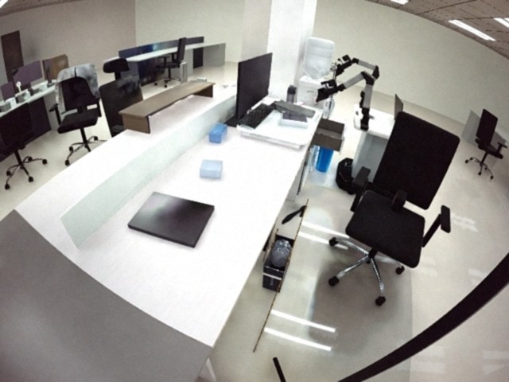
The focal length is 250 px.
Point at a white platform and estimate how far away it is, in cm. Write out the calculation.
Location: (275, 129)
Edges: (237, 129), (314, 129)
Span in pixels = 314 - 237 = 77 px
Physical span ≈ 49.0 cm
Distance = focal length · physical span / span in pixels = 250 · 49.0 / 77 = 159.1 cm
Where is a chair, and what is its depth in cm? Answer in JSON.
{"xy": [409, 156], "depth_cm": 138.3}
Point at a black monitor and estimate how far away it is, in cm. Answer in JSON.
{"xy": [251, 78], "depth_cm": 138.4}
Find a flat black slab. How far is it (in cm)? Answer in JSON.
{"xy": [171, 211], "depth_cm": 92.7}
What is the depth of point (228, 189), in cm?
109.9
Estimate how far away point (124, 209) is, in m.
0.936
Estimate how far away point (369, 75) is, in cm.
165.0
